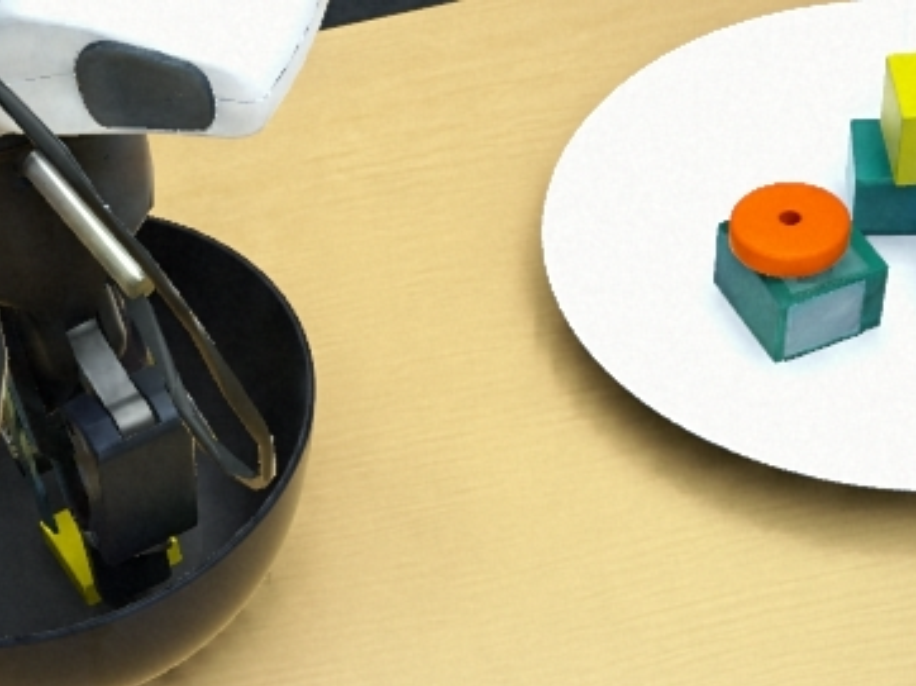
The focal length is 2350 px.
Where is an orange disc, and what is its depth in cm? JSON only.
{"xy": [805, 236], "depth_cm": 70.8}
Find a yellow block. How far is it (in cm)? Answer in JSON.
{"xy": [914, 89], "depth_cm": 72.2}
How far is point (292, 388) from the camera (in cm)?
68.7
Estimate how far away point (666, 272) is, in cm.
75.5
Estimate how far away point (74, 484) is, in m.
0.64
